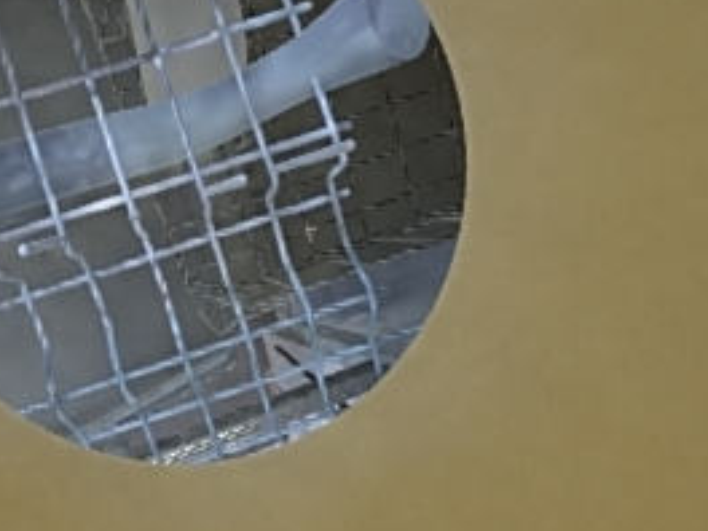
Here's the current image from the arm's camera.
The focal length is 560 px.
the dishwasher rack at (162, 143) → the spot at (65, 390) length: 28.7 cm
the spot at (181, 379) rearward offset from the spot at (607, 132): 46.4 cm
depth diff the dishwasher rack at (162, 143) - the spot at (73, 497): 21.9 cm
